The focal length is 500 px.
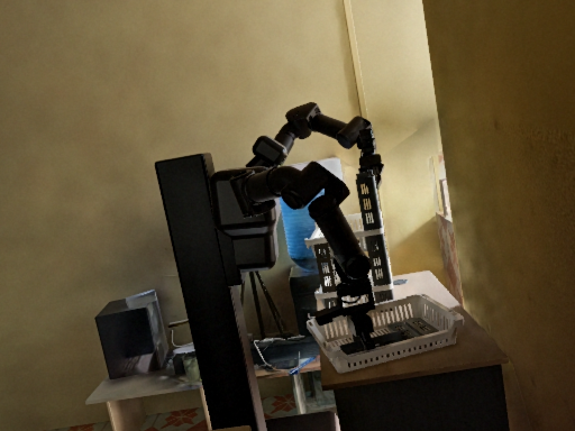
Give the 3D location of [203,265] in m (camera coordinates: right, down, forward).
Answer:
(-0.298, 0.178, 1.779)

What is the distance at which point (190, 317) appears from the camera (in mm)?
1811

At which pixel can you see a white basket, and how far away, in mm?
[452,317], 1469 mm

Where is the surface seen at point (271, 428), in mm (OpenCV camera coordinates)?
(-70, 910, 2138)

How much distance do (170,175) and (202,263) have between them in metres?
0.328

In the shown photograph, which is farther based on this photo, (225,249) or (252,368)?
(252,368)

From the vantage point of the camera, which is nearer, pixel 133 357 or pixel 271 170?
pixel 271 170

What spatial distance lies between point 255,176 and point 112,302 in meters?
1.637

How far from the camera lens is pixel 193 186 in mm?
1737

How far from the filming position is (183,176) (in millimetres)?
1734

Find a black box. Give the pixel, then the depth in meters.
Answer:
(125, 351), 2.518 meters

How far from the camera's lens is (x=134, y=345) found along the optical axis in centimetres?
251.8

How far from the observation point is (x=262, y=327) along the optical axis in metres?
2.619

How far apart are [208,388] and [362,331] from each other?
731mm

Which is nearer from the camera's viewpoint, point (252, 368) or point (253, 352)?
point (252, 368)

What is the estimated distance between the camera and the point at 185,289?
179.6cm

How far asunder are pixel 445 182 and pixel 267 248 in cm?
113.0

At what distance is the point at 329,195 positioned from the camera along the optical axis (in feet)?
4.336

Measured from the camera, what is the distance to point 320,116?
80.14 inches
